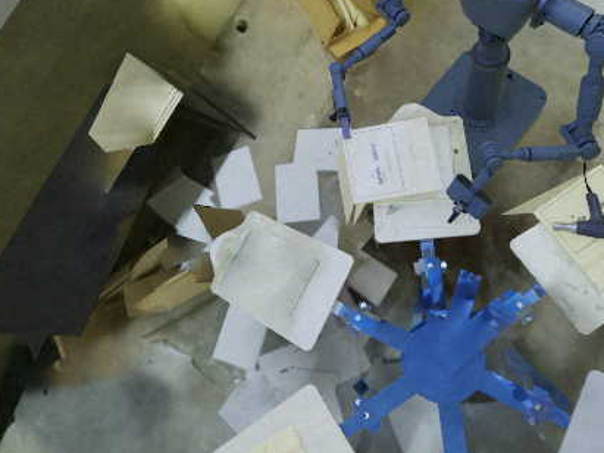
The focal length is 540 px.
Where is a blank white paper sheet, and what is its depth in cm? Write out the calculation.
Position in the image: (296, 191)
Opposite edges: (296, 167), (298, 220)
Size in the image = sqrt((298 - 296)^2 + (220 - 167)^2) = 53 px
Real size ≈ 31.8 cm
Depth = focal length * real size / size in the image = 540 * 31.8 / 53 = 324.0 cm
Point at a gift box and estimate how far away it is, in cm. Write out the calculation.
Position in the image: (396, 152)
Opposite edges: (376, 126), (393, 198)
Size in the image = sqrt((393 - 376)^2 + (198 - 126)^2) = 74 px
Real size ≈ 29.5 cm
Depth = focal length * real size / size in the image = 540 * 29.5 / 74 = 215.3 cm
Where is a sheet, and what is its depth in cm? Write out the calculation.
Position in the image: (174, 205)
Opposite edges: (162, 216), (195, 181)
Size in the image = sqrt((195 - 162)^2 + (216 - 181)^2) = 48 px
Real size ≈ 28.9 cm
Depth = focal length * real size / size in the image = 540 * 28.9 / 48 = 325.1 cm
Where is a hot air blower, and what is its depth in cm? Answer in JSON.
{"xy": [597, 231], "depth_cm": 184.2}
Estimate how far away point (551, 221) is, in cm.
193.7
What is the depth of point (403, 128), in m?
2.08
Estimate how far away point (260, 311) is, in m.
2.08
